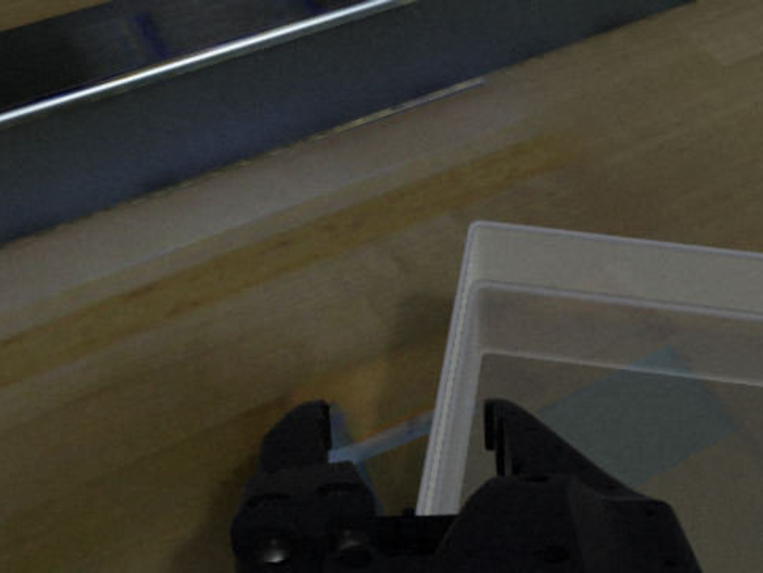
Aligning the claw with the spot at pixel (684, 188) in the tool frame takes 0.094 m right and 0.026 m up.
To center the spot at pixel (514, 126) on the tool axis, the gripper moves 0.033 m right and 0.045 m up.
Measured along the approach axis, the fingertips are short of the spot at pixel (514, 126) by 0.164 m.
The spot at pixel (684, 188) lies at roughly 0.325 m from the camera.
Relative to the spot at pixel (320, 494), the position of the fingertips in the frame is higher.
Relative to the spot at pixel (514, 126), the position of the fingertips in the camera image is lower.
